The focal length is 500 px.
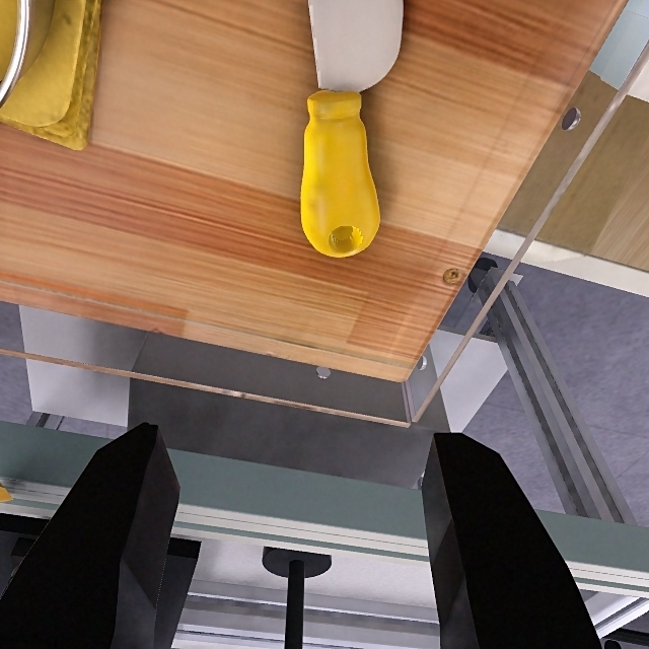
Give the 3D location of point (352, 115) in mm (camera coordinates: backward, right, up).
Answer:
(-151, 8, 63)

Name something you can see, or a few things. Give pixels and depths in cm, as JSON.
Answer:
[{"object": "toy knife", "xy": [331, 168], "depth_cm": 15.7}, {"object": "silver pan", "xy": [30, 38], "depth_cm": 12.6}]

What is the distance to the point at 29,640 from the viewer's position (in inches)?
2.68

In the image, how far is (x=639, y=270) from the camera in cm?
29.7

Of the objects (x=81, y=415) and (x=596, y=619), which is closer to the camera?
(x=596, y=619)

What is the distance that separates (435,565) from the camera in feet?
0.304

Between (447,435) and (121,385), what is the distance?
71.9 cm

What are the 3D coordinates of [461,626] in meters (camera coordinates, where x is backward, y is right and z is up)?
(-0.074, 0.020, -0.045)

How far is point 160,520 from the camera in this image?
0.095 m

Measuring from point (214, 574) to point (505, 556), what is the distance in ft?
1.506

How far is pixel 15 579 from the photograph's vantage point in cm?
7.3

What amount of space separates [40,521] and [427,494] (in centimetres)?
31.6

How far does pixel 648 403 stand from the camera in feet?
3.436

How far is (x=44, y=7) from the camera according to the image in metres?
0.128

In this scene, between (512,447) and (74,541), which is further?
(512,447)

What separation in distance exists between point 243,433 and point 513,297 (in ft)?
1.389

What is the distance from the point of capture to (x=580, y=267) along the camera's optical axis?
0.967 feet

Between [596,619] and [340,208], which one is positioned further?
[596,619]
